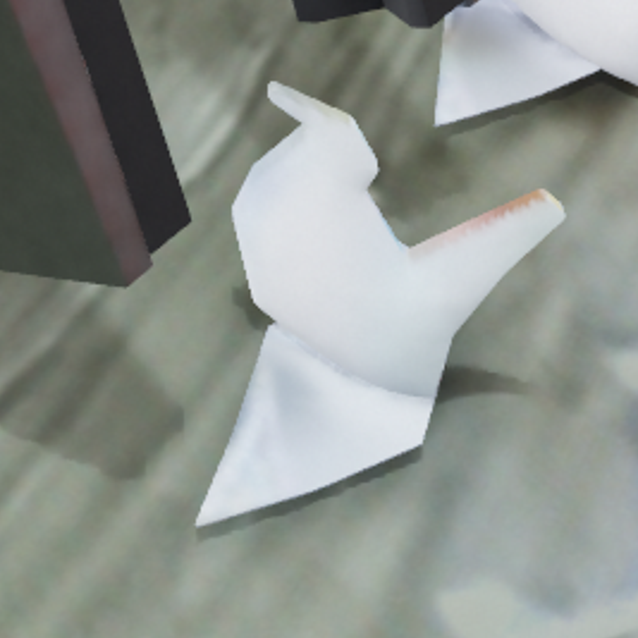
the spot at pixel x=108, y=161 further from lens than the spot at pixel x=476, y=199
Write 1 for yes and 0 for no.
0
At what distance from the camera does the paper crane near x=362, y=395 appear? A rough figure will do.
Roughly 32 centimetres
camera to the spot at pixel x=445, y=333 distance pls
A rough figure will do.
Roughly 31 centimetres
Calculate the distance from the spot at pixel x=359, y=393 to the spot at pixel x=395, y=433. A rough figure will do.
Roughly 1 centimetre
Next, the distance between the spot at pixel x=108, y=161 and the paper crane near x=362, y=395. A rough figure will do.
Roughly 6 centimetres
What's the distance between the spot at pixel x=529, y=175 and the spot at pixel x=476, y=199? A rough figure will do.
Roughly 1 centimetre
